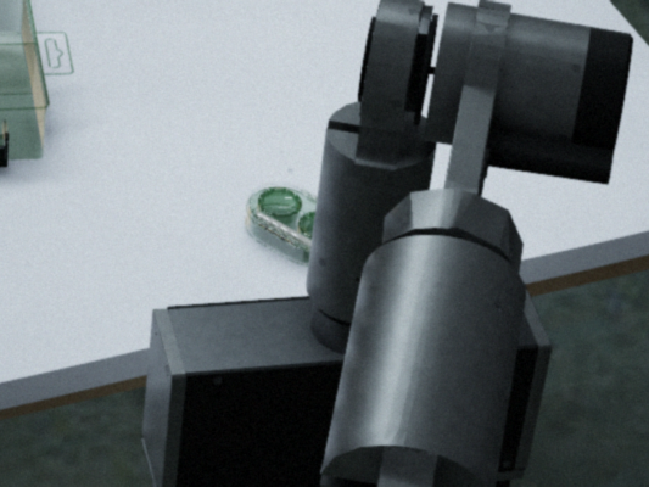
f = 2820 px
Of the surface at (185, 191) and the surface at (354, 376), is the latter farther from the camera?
no
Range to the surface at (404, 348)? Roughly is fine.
roughly 97 cm
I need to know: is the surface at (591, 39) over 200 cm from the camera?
no
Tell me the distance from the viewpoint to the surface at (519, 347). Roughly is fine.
roughly 116 cm
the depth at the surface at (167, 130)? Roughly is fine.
roughly 169 cm
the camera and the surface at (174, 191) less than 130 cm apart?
no
